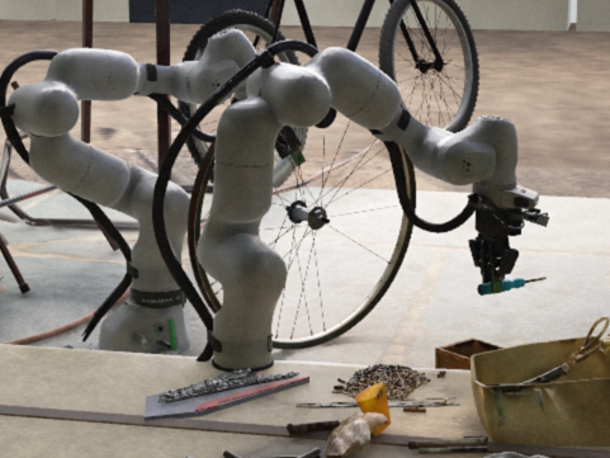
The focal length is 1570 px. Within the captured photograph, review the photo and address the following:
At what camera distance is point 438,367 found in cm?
322.7

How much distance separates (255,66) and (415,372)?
2.102 ft

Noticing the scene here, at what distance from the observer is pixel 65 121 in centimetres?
320.6

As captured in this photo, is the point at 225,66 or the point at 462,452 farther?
the point at 225,66

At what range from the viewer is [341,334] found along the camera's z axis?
3554 mm

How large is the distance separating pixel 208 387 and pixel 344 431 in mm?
347

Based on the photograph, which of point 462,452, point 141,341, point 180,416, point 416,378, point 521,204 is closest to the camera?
point 462,452

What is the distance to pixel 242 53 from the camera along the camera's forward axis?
11.361 ft

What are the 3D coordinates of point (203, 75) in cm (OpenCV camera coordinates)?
(-22.1, -33.5, 342.8)

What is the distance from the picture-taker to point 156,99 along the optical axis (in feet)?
11.634

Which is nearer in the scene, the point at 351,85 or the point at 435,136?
the point at 351,85

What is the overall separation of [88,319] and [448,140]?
1068mm

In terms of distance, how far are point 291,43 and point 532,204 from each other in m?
0.582

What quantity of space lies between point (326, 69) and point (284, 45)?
0.103 metres

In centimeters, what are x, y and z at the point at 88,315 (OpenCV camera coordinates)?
(-50.9, 20.3, 369.3)

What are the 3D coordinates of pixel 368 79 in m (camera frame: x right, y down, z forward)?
(0.118, -0.278, 2.921)

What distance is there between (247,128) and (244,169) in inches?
2.93

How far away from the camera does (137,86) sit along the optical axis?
3.456m

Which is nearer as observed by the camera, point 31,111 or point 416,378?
point 416,378

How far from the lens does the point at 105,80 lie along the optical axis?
3.300m

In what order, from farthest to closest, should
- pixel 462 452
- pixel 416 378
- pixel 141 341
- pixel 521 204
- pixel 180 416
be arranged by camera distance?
pixel 141 341
pixel 521 204
pixel 416 378
pixel 180 416
pixel 462 452

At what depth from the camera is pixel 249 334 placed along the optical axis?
9.609 feet

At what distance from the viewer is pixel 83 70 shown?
327.3 cm
